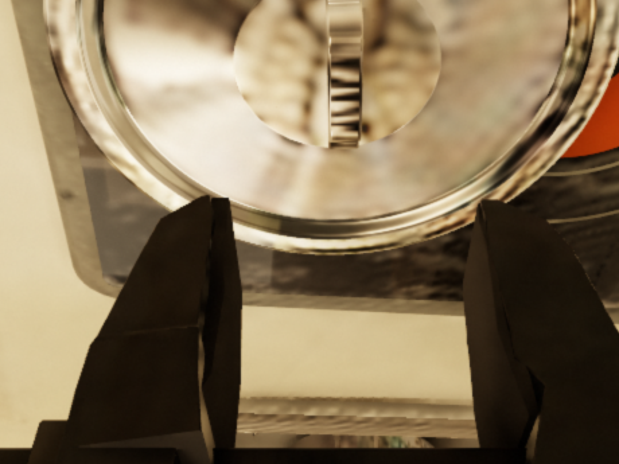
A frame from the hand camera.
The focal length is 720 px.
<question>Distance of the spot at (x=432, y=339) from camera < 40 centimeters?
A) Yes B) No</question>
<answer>A)</answer>
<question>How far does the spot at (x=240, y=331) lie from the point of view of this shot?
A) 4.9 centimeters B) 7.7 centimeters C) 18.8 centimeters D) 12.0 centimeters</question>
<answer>D)</answer>
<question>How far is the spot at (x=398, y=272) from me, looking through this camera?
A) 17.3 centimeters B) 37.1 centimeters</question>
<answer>A)</answer>
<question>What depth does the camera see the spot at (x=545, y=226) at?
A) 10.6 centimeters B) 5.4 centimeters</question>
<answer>A)</answer>
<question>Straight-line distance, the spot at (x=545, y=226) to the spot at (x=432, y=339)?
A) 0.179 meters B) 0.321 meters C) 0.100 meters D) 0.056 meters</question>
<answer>C)</answer>
